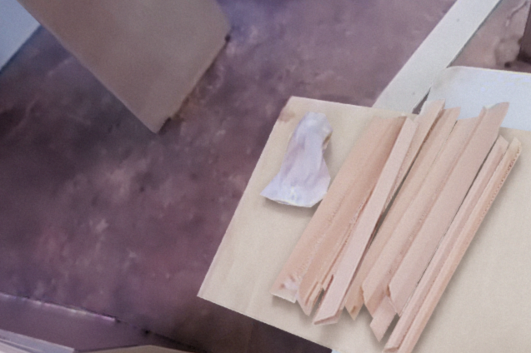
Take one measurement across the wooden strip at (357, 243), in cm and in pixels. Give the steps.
Actual size ≈ 27.6 cm
Opposite edges: (323, 324), (411, 120)
Apparent size = √((411 - 323)² + (324 - 120)²) = 222 px
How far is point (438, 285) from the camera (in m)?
0.429
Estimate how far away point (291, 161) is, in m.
0.533
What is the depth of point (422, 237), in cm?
44.0
